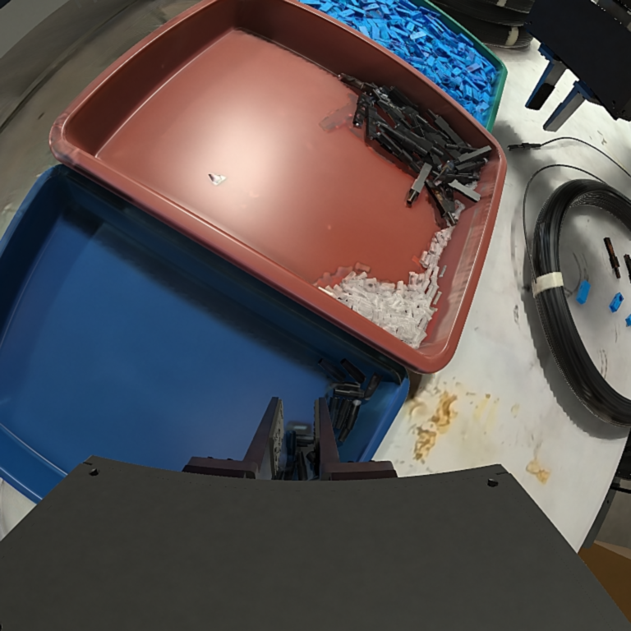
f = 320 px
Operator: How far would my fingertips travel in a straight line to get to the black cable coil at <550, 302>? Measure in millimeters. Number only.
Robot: 241
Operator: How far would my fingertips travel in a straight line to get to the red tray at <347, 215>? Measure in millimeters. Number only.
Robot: 169
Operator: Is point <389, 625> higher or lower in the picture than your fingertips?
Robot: lower
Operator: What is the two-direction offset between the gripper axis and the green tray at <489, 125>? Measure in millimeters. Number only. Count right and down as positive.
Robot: 215, -263
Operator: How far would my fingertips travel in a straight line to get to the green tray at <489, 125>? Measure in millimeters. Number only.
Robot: 374
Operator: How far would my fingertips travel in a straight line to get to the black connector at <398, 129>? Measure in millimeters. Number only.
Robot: 274
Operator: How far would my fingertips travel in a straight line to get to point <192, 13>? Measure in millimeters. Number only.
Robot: 345
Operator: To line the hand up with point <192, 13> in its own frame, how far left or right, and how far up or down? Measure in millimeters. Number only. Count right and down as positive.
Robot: -100, -326
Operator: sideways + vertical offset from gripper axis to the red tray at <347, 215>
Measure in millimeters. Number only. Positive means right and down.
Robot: 37, -130
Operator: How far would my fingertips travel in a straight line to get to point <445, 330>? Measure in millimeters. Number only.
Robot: 131
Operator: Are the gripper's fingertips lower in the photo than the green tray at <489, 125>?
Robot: yes
